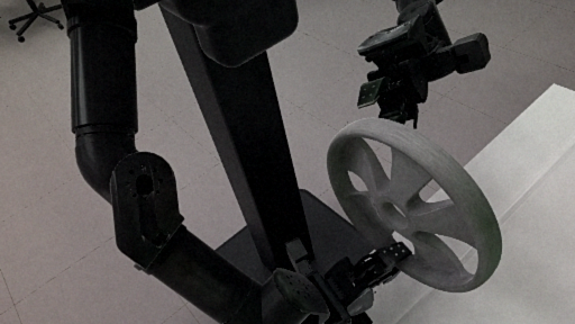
For the log: distance between the spot at pixel (233,96) and the gray spoked wheel at (419,161) in centimetres? Leave out the unit.
Answer: 57.6
Where along the depth axis is the gray spoked wheel at (419,161), counting from the camera in centimetres? Leave out the unit.
Answer: 52.9
Estimate depth: the spot at pixel (233,96). Report lengths in centimetres. Leave out the unit.
Answer: 100.8
Estimate the distance from the camera to the spot at pixel (352,179). Report lengths in centimetres. Leave out the unit.
Answer: 223.1
